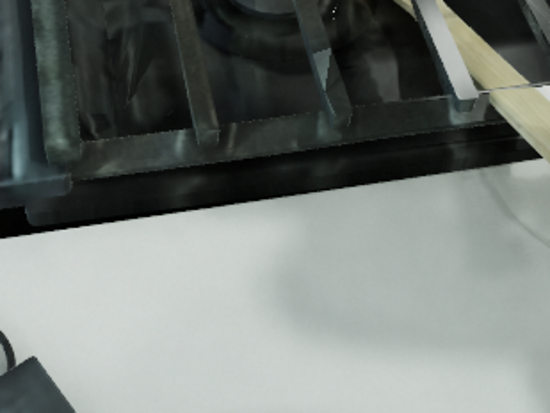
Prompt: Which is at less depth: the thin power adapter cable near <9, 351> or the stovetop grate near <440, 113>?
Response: The thin power adapter cable.

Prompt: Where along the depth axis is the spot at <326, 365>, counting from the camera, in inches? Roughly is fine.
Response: 16 in.

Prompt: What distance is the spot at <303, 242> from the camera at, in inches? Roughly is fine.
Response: 17 in.

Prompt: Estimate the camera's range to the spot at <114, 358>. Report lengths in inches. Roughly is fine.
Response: 16 in.

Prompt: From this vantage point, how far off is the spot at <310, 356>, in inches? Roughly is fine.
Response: 16 in.

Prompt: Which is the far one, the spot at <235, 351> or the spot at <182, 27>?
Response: The spot at <182, 27>.

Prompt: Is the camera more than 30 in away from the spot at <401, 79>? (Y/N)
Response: N.

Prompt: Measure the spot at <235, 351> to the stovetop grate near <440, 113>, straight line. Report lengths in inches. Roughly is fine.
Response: 6 in.

